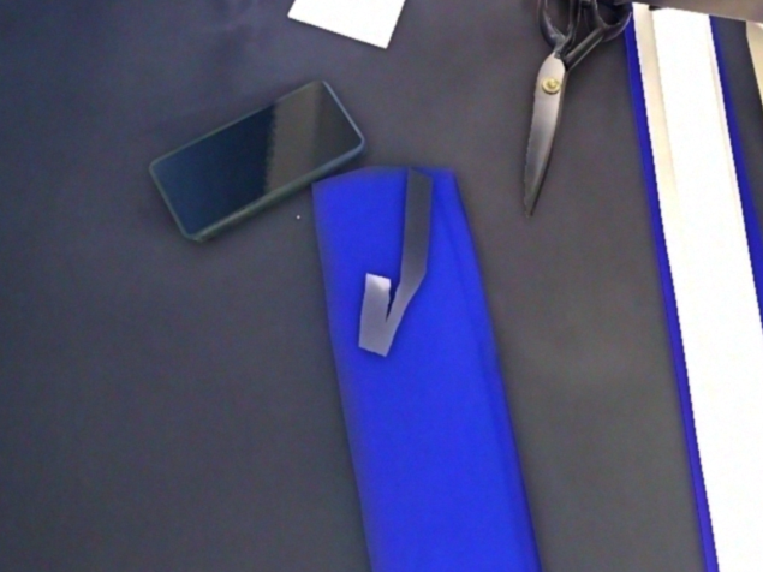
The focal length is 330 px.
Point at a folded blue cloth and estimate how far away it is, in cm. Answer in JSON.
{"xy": [457, 519], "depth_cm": 22.1}
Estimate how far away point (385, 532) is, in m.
0.22
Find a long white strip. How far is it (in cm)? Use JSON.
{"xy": [679, 267], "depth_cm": 26.9}
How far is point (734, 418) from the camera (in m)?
0.24
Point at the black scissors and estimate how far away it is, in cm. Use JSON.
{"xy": [547, 138], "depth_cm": 28.3}
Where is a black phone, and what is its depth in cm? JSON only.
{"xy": [222, 178], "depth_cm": 26.1}
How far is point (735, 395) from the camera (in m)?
0.25
